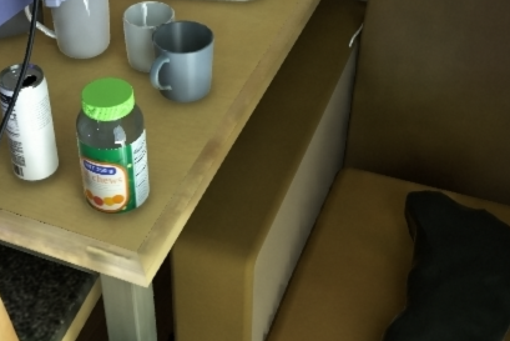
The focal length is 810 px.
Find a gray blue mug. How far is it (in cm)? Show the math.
Position in the image: (190, 60)
Edge pixels: (178, 102), (184, 21)
Apparent size = √((184 − 178)² + (102 − 21)²) = 81 px
Real size ≈ 11.9 cm
Distance = focal length × real size ÷ apparent size = 810 × 11.9 ÷ 81 = 119.0 cm
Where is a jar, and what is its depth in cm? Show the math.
Position in the image: (102, 155)
Edge pixels: (79, 162), (146, 156)
Apparent size = √((146 − 79)² + (162 − 156)²) = 67 px
Real size ≈ 7.9 cm
Distance = focal length × real size ÷ apparent size = 810 × 7.9 ÷ 67 = 95.5 cm
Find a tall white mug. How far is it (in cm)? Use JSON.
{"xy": [84, 33], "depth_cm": 122.6}
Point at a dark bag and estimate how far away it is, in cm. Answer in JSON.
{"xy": [476, 282], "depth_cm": 118.8}
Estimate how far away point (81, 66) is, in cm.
124.5
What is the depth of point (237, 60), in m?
1.256
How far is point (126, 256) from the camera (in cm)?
92.8
